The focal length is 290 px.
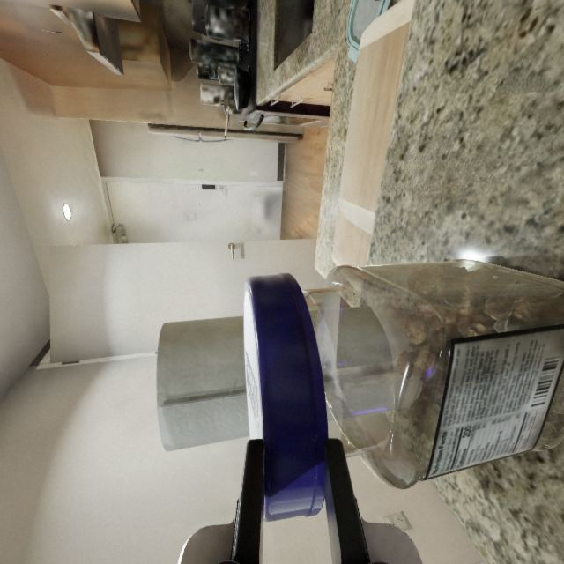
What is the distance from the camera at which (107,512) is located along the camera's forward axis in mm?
1280

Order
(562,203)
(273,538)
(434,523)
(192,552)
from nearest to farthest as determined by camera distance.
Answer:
(192,552) < (562,203) < (273,538) < (434,523)

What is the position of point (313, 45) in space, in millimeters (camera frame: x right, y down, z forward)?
(91, -689, 835)

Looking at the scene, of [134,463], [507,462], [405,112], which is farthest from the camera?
[134,463]

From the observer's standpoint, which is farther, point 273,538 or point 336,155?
point 273,538

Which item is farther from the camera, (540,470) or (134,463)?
(134,463)

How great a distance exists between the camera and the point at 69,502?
4.286 ft

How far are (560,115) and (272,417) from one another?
0.258 meters

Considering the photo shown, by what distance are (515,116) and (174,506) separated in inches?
68.01

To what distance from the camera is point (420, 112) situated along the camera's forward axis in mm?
305

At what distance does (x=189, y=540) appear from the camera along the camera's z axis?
0.071m

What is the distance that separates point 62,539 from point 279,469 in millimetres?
1735

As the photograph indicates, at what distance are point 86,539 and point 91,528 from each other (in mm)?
40

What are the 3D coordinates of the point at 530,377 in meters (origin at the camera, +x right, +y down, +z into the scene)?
(0.140, 0.054, 0.161)

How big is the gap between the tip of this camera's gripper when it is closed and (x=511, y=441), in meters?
0.156

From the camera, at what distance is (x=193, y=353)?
0.282m

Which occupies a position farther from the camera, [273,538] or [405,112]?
[273,538]

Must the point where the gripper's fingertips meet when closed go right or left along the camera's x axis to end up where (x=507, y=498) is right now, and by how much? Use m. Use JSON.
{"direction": "right", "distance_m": 0.183}

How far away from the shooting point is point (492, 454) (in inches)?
6.86

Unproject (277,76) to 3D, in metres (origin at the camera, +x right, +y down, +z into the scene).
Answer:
(-0.021, -0.877, 1.222)

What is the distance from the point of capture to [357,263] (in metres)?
0.626

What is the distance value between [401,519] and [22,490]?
1.762m

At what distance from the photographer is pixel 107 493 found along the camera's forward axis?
1.347m

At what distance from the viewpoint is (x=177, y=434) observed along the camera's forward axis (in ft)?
0.881

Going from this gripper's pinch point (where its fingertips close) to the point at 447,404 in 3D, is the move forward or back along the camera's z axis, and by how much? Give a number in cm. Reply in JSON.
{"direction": "forward", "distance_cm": 4.7}

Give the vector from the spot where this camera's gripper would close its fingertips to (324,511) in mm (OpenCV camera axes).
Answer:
(193, 996, 1223)

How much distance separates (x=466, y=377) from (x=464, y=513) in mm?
238
